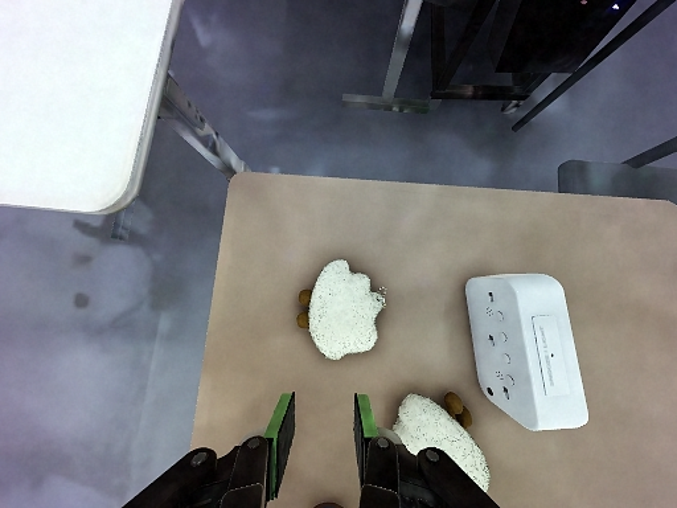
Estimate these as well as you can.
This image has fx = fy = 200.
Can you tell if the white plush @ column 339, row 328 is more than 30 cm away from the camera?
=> nope
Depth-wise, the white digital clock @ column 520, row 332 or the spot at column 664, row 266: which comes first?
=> white digital clock @ column 520, row 332
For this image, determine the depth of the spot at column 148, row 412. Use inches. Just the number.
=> 40.8
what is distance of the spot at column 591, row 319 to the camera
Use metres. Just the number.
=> 0.242
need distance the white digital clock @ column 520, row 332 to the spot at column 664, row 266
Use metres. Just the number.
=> 0.269
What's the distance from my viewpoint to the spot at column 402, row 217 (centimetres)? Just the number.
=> 25.7
